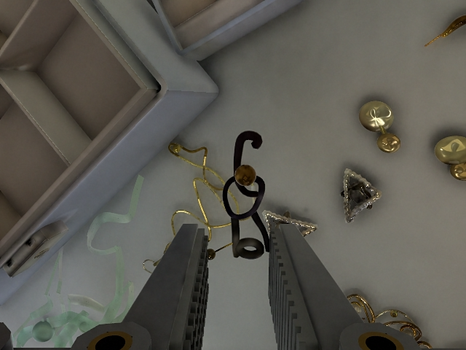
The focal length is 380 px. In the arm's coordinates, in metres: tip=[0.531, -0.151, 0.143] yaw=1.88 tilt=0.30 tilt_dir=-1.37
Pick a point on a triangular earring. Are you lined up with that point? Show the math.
Triangular earring: pixel (359, 195)
Where the gripper would land: (288, 194)
Error right in the image ≈ 0.035 m
Error up in the image ≈ 0.005 m
Image right, in the arm's axes = (cos(yaw), sin(yaw)) = (cos(1.88), sin(1.88)) = (-0.304, 0.953)
Image up, in the arm's axes = (-sin(yaw), cos(yaw)) = (-0.953, -0.304)
Move = error right × image right + error up × image up = 0.035 × (-0.304, 0.953) + 0.005 × (-0.953, -0.304) = (-0.015, 0.032) m
Target = tip + move = (0.531, -0.151) + (-0.015, 0.032) = (0.516, -0.119) m
Length of the move = √((-0.015)² + 0.032²) = 0.035 m
Lined up (within 0.02 m)? 0.035 ≥ 0.02, so no
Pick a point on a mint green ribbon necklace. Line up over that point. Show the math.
Mint green ribbon necklace: pixel (76, 321)
Where the gripper would land: (288, 194)
Error right in the image ≈ -0.134 m
Error up in the image ≈ -0.091 m
Image right, in the arm's axes = (cos(yaw), sin(yaw)) = (cos(1.88), sin(1.88)) = (-0.304, 0.953)
Image up, in the arm's axes = (-sin(yaw), cos(yaw)) = (-0.953, -0.304)
Move = error right × image right + error up × image up = -0.134 × (-0.304, 0.953) + (-0.091) × (-0.953, -0.304) = (0.127, -0.100) m
Target = tip + move = (0.531, -0.151) + (0.127, -0.100) = (0.658, -0.251) m
Length of the move = √(0.127² + (-0.100)²) = 0.162 m
Lined up before the move (within 0.02 m)? 0.162 ≥ 0.02, so no
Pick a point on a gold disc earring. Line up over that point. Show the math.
Gold disc earring: pixel (370, 116)
Where the gripper would land: (288, 194)
Error right in the image ≈ 0.038 m
Error up in the image ≈ 0.041 m
Image right, in the arm's axes = (cos(yaw), sin(yaw)) = (cos(1.88), sin(1.88)) = (-0.304, 0.953)
Image up, in the arm's axes = (-sin(yaw), cos(yaw)) = (-0.953, -0.304)
Move = error right × image right + error up × image up = 0.038 × (-0.304, 0.953) + 0.041 × (-0.953, -0.304) = (-0.051, 0.024) m
Target = tip + move = (0.531, -0.151) + (-0.051, 0.024) = (0.480, -0.127) m
Length of the move = √((-0.051)² + 0.024²) = 0.056 m
Lined up before the move (within 0.02 m)? 0.056 ≥ 0.02, so no
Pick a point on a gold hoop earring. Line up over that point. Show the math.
Gold hoop earring: pixel (408, 324)
Where the gripper would land: (288, 194)
Error right in the image ≈ 0.061 m
Error up in the image ≈ -0.058 m
Image right, in the arm's axes = (cos(yaw), sin(yaw)) = (cos(1.88), sin(1.88)) = (-0.304, 0.953)
Image up, in the arm's axes = (-sin(yaw), cos(yaw)) = (-0.953, -0.304)
Move = error right × image right + error up × image up = 0.061 × (-0.304, 0.953) + (-0.058) × (-0.953, -0.304) = (0.037, 0.076) m
Target = tip + move = (0.531, -0.151) + (0.037, 0.076) = (0.568, -0.075) m
Length of the move = √(0.037² + 0.076²) = 0.085 m
Lined up before the move (within 0.02 m)? 0.085 ≥ 0.02, so no
